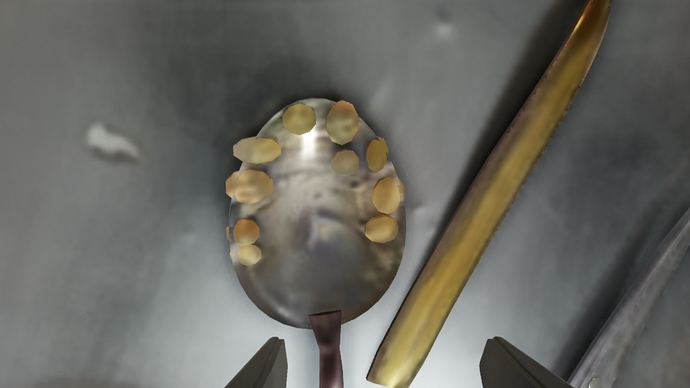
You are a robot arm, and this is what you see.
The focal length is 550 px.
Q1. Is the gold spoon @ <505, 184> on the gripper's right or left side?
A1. Right

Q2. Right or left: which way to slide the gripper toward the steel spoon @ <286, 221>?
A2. Left

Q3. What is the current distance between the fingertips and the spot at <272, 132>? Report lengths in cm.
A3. About 5.8 centimetres

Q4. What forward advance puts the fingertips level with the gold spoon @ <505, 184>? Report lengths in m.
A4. About 0.054 metres

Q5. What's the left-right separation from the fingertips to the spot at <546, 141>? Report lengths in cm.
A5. Right: 4.7 centimetres

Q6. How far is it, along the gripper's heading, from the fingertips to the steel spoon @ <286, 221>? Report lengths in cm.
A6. About 4.2 centimetres

